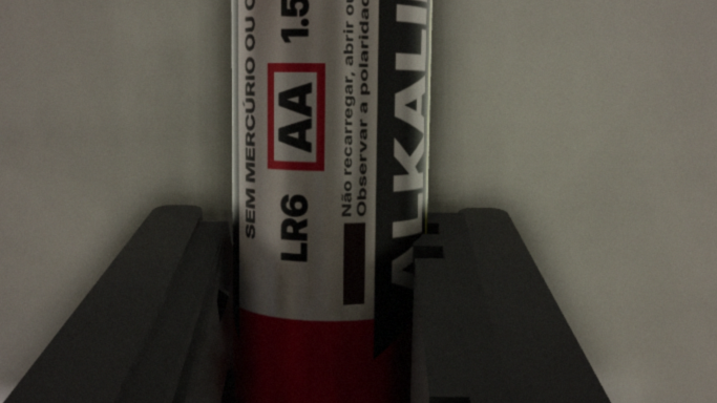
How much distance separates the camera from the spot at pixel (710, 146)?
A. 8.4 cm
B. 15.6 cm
A.
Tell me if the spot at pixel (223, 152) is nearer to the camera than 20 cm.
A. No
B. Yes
B.
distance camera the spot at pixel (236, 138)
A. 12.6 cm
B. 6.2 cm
B.
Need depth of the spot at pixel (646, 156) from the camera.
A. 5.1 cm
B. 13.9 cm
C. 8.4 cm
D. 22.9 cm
C.
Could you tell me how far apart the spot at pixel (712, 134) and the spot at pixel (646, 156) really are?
0.7 cm
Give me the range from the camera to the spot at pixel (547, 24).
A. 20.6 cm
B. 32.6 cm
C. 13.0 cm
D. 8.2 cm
D.
